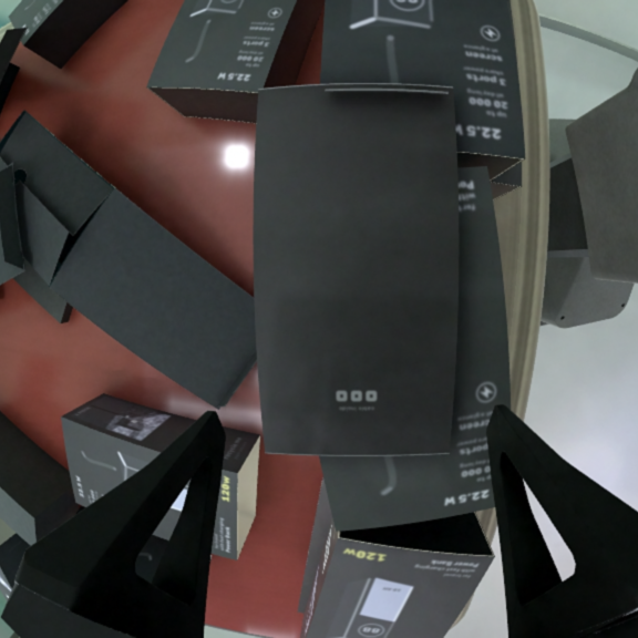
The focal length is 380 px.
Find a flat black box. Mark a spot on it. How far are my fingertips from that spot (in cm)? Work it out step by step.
Where the fingertips would meet: at (353, 423), depth ≈ 11.6 cm
Flat black box: at (321, 286), depth ≈ 15.3 cm
Forward = object depth - fingertip depth = 15.3 - 11.6 = 3.7 cm
Right of the fingertips ≈ -1.4 cm
Down from the fingertips ≈ -4.7 cm
Distance = √(forward² + right² + down²) = √(3.7² + (-1.4)² + (-4.7)²) = 6.1 cm
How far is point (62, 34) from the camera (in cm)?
22.8
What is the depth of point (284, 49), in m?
0.223
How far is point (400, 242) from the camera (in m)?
0.151
